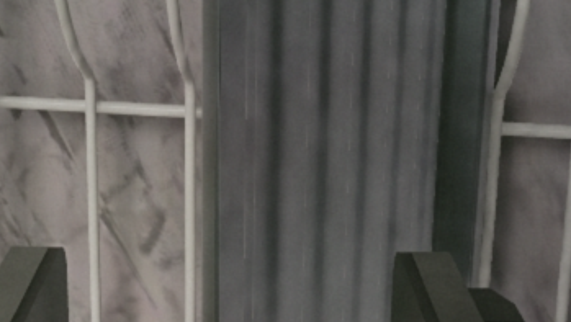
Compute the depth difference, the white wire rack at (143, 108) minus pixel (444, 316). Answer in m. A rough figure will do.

0.18

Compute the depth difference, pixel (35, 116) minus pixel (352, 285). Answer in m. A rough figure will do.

0.10

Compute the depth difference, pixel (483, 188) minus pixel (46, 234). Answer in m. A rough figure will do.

-0.05

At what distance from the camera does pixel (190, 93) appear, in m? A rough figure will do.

0.31

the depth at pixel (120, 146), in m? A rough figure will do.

0.34

